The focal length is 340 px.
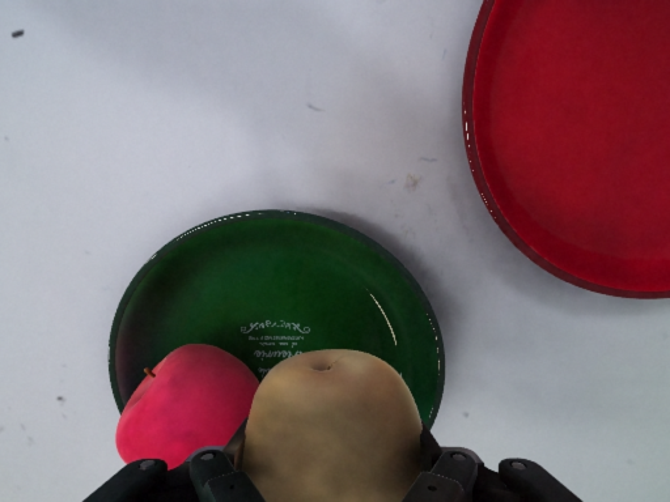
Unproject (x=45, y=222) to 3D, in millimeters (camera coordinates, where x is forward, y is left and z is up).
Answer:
(239, 204, 20)

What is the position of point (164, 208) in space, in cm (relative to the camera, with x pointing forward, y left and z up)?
(23.7, 11.9, 3.0)

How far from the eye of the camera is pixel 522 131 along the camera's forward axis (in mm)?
223

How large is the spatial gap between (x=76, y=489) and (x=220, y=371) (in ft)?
0.699

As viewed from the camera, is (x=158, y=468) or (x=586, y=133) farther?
(x=586, y=133)

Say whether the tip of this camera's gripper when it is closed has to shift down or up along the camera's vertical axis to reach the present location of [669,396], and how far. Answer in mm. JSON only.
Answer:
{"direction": "down", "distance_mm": 25}

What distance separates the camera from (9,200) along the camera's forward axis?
0.236 m

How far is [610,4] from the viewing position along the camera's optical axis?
20.6 cm

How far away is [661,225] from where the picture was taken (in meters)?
0.236

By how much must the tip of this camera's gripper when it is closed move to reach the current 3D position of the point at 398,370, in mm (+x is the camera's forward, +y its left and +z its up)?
(88, -48, -1)

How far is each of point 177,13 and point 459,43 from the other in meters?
0.178

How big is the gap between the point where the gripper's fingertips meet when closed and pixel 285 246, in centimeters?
12.0

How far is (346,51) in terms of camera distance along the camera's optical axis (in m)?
0.215

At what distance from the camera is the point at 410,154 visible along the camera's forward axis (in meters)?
0.228

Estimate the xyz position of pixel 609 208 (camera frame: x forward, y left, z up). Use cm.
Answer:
(23.3, -18.8, 2.9)

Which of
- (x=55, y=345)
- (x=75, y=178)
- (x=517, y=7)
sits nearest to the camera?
(x=517, y=7)

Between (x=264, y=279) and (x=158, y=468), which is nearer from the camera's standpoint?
(x=158, y=468)

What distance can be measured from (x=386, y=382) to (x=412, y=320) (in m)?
0.101

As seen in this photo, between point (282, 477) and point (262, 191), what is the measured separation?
0.169 meters

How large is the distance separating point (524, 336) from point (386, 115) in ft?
0.625

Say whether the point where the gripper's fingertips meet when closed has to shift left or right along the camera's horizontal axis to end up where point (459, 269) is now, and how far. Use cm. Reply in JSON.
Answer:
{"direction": "right", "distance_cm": 9.0}

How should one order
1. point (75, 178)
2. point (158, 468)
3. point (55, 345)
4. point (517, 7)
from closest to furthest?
point (158, 468) < point (517, 7) < point (75, 178) < point (55, 345)

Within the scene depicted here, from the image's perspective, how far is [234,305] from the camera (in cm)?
24.9

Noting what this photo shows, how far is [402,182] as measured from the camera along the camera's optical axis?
9.14 inches

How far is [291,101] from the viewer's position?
0.222 meters

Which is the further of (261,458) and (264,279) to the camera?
(264,279)

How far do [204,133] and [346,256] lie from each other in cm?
12.5
